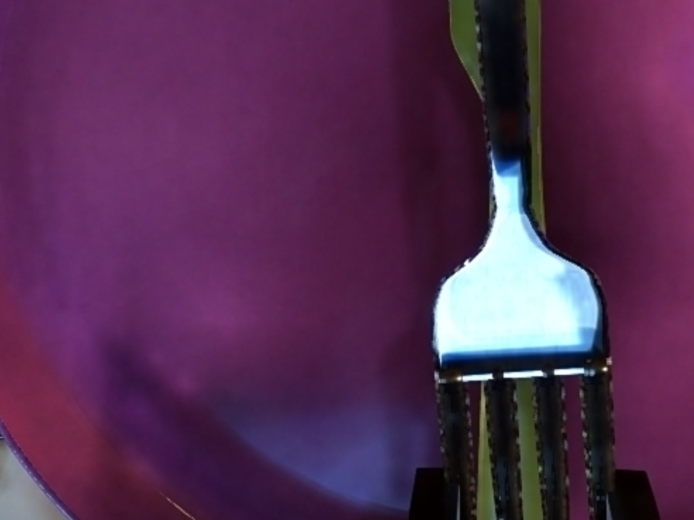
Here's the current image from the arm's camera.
The spot at pixel column 677, row 143 is more remote from the camera than the spot at pixel column 450, row 320 by 1.2 inches.
The spot at pixel column 215, row 131 is more remote from the camera than the metal fork @ column 481, row 337 by 1.2 inches.
The spot at pixel column 64, row 130 is more remote from the camera than the spot at pixel column 511, row 471 by 1.2 inches.
From the viewpoint of this photo, the spot at pixel column 374, row 28 is 8.0 inches away.
Seen from the camera, the spot at pixel column 432, row 395 lies at a depth of 8.6 inches.
